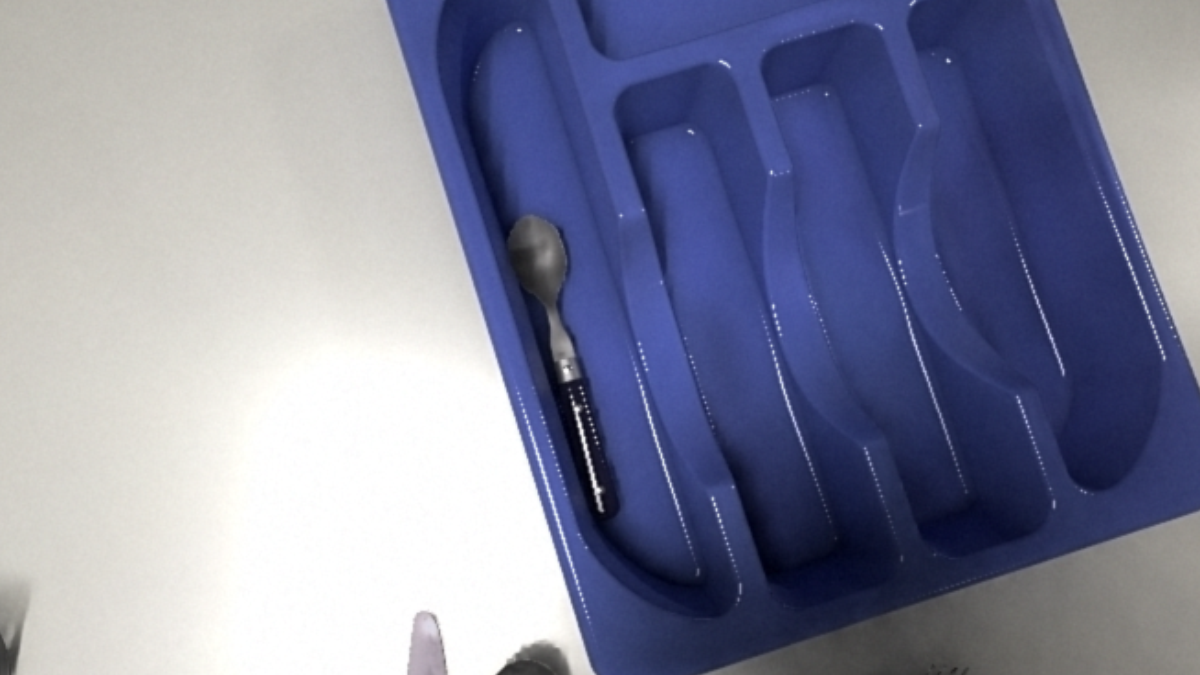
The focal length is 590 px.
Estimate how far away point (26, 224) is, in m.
0.290
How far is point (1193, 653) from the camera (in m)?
0.286
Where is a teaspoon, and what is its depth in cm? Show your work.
Position in the image: (544, 265)
Edge pixels: (524, 216), (618, 511)
Size in the image = √((618 − 524)² + (511 − 216)²) = 310 px
Real size ≈ 14.8 cm
Depth = focal length × real size ÷ size in the image = 590 × 14.8 ÷ 310 = 28.2 cm
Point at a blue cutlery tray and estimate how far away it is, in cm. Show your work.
Position in the image: (747, 76)
Edge pixels: (486, 322), (1098, 121)
Size in the image = √((1098 − 486)² + (322 − 121)²) = 644 px
Real size ≈ 27.8 cm
Depth = focal length × real size ÷ size in the image = 590 × 27.8 ÷ 644 = 25.5 cm
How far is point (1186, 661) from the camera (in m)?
0.285
